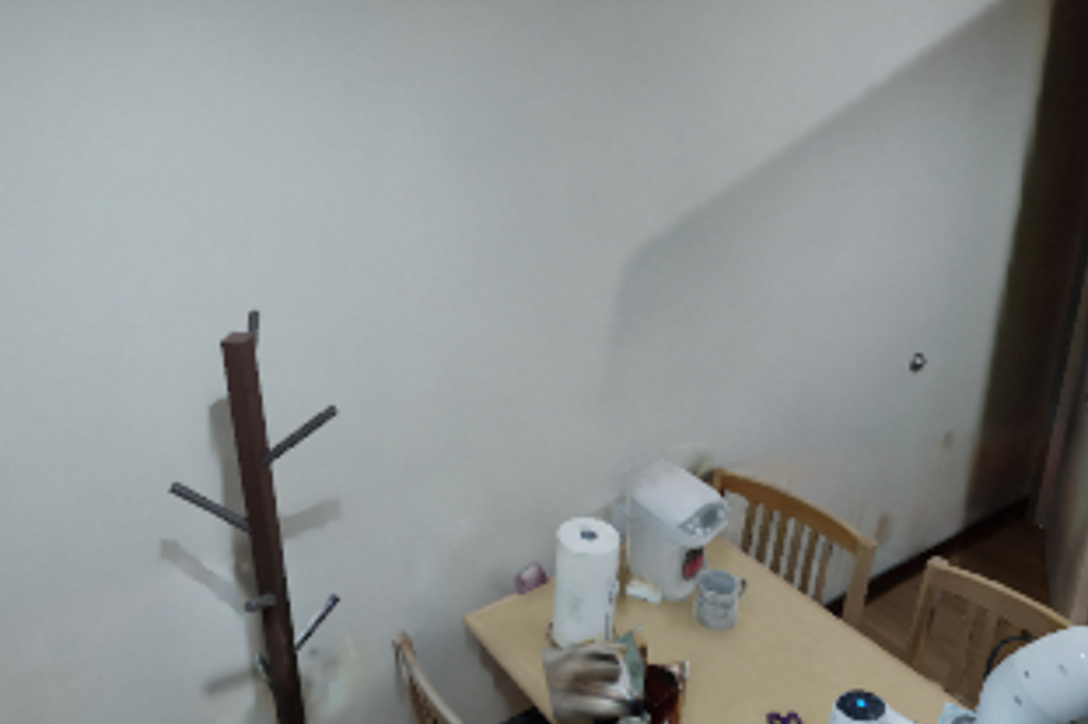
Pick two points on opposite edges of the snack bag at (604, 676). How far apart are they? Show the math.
Physical span ≈ 21.3 cm
Endpoints: (545, 688), (642, 669)
Span in pixels = √((642 - 545)² + (688 - 669)²) = 99 px
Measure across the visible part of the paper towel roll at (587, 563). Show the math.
Physical span ≈ 29.3 cm
Endpoints: (581, 646), (591, 517)
Span in pixels = √((591 - 581)² + (646 - 517)²) = 129 px
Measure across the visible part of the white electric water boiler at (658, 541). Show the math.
Physical span ≈ 29.0 cm
Endpoints: (636, 575), (699, 482)
Span in pixels = √((699 - 636)² + (575 - 482)²) = 112 px
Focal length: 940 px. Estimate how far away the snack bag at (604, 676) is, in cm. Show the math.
Depth = focal length × physical span / span in pixels = 940 × 21.3 / 99 = 202.2 cm
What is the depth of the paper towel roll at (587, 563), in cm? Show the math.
Depth = focal length × physical span / span in pixels = 940 × 29.3 / 129 = 213.5 cm
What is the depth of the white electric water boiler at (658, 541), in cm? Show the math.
Depth = focal length × physical span / span in pixels = 940 × 29.0 / 112 = 243.4 cm
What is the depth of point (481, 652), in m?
2.45
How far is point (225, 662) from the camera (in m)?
2.06
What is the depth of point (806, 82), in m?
2.41
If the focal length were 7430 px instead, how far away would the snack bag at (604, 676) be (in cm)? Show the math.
Depth = focal length × physical span / span in pixels = 7430 × 21.3 / 99 = 1598.6 cm
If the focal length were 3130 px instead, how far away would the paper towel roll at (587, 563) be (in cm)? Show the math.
Depth = focal length × physical span / span in pixels = 3130 × 29.3 / 129 = 710.9 cm
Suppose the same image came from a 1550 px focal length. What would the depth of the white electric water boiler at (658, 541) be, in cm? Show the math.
Depth = focal length × physical span / span in pixels = 1550 × 29.0 / 112 = 401.3 cm
